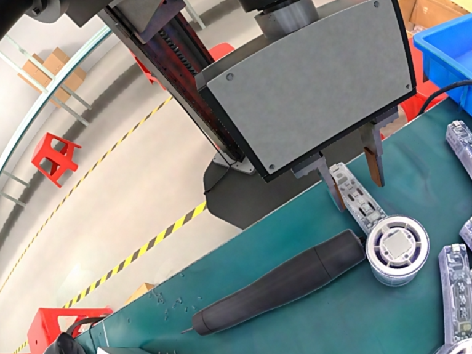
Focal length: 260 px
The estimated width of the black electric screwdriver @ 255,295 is 38 millimetres.
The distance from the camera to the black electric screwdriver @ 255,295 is 255 millimetres.
